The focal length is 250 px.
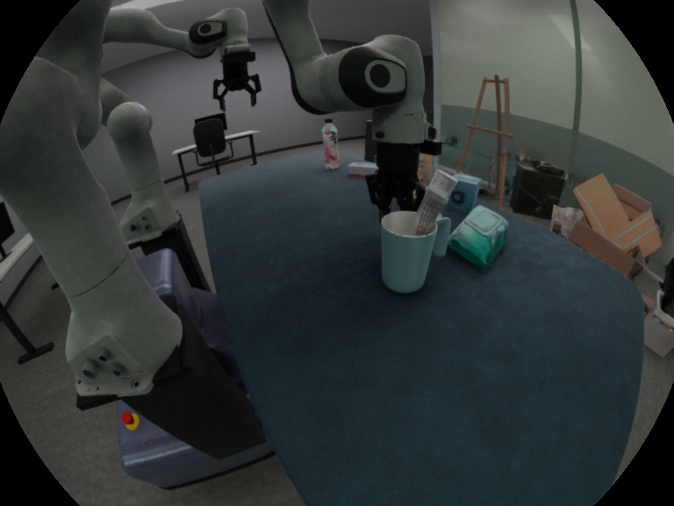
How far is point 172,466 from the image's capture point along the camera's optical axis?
0.385m

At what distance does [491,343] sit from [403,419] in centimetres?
15.6

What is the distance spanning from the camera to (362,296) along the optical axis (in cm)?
36.2

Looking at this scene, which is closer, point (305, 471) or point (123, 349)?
point (305, 471)

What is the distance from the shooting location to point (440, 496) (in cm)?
12.9

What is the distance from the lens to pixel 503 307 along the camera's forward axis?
0.313 meters

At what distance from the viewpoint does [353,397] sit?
0.231 meters

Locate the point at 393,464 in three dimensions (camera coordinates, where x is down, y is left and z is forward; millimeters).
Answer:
(193, -52, 165)

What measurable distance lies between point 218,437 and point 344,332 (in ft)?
1.232

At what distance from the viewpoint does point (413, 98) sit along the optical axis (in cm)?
31.2

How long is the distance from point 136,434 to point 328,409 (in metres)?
0.718

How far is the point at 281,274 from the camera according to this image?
0.417m

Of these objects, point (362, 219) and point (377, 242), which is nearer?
point (377, 242)

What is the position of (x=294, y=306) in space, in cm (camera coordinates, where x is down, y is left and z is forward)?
(7.7, 6.2, 35.3)

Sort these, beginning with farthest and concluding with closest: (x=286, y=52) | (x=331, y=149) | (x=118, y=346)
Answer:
1. (x=331, y=149)
2. (x=286, y=52)
3. (x=118, y=346)

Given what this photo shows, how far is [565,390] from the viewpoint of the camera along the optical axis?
17.8 centimetres

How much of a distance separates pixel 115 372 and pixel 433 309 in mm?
437
